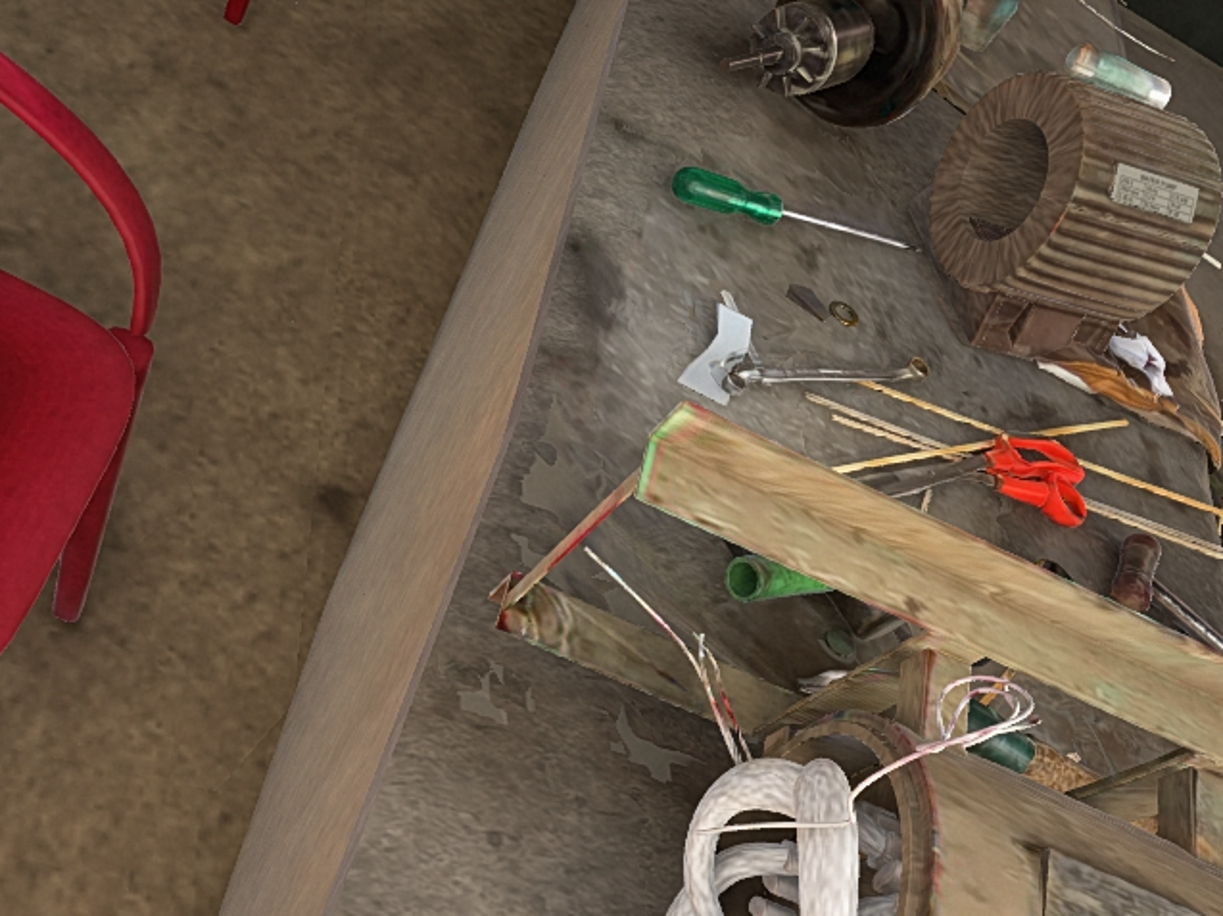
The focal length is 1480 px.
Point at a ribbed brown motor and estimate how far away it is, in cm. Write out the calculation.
Pixel: (1070, 258)
Opposite edges: (983, 94), (1142, 314)
Apparent size = sqrt((1142 - 983)^2 + (314 - 94)^2) = 271 px
True size: about 23.3 cm
Distance = focal length * true size / apparent size = 1480 * 23.3 / 271 = 127.2 cm
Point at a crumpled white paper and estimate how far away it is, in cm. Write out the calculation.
Pixel: (1139, 352)
Opposite edges: (1120, 336), (1176, 410)
Apparent size = sqrt((1176 - 1120)^2 + (410 - 336)^2) = 93 px
True size: about 8.2 cm
Distance = focal length * true size / apparent size = 1480 * 8.2 / 93 = 130.5 cm
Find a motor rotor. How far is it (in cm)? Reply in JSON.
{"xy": [838, 14], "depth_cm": 126.7}
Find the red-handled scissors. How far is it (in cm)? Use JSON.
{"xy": [1049, 504], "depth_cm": 114.6}
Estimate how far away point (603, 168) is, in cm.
119.6
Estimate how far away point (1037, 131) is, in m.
1.27
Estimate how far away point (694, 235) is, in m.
1.19
